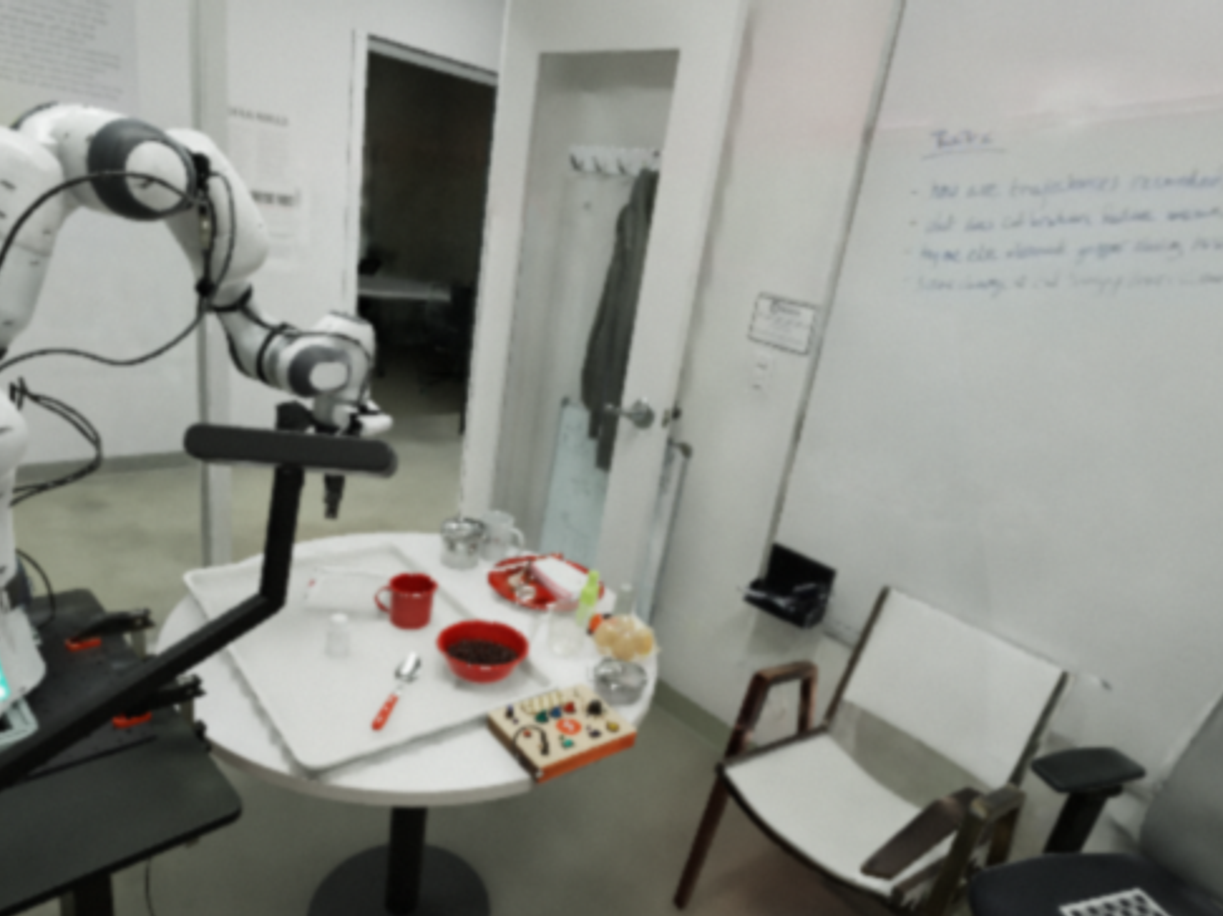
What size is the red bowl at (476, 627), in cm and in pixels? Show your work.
True span: about 15.8 cm
Edges: (437, 651), (527, 651)
Span in the image = 527 - 437 = 90 px
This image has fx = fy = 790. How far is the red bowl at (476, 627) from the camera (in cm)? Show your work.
Depth = focal length * true span / span in the image = 790 * 15.8 / 90 = 138.7 cm
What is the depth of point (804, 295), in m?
2.079
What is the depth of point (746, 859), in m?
2.082
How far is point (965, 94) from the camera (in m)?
1.722
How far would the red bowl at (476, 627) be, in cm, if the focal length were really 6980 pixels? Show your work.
Depth = focal length * true span / span in the image = 6980 * 15.8 / 90 = 1225.4 cm
